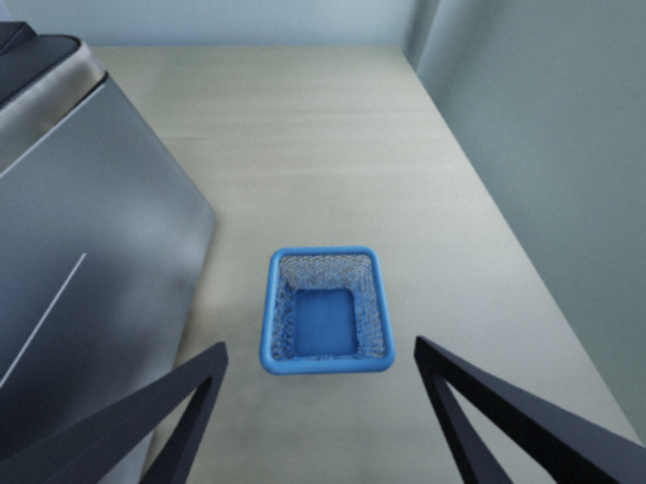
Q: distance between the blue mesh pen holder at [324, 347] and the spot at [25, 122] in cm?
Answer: 24.0 centimetres.
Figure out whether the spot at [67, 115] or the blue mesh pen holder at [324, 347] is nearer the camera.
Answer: The spot at [67, 115].
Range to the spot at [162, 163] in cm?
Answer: 17.6 centimetres.
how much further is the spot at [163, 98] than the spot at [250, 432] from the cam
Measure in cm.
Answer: 26.9 centimetres.
